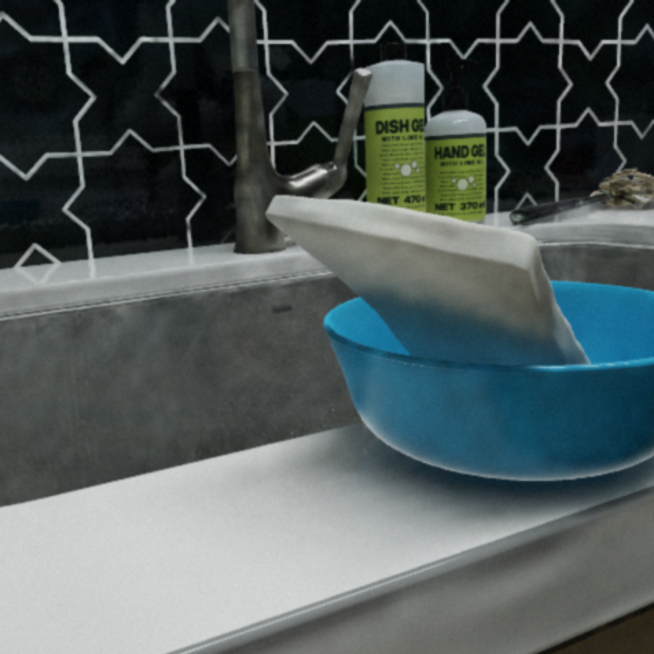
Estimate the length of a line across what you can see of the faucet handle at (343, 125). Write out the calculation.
Real span ≈ 10.7 cm
Opposite edges: (330, 178), (359, 68)
Span in the image = √((359 − 330)² + (178 − 68)²) = 114 px
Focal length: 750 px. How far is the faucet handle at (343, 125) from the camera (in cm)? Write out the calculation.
Depth = focal length × real span ÷ span in the image = 750 × 10.7 ÷ 114 = 70.4 cm
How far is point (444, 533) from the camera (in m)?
0.19
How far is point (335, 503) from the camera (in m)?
0.21
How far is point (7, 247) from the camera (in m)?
0.73
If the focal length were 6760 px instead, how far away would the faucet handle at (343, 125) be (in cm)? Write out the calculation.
Depth = focal length × real span ÷ span in the image = 6760 × 10.7 ÷ 114 = 634.5 cm
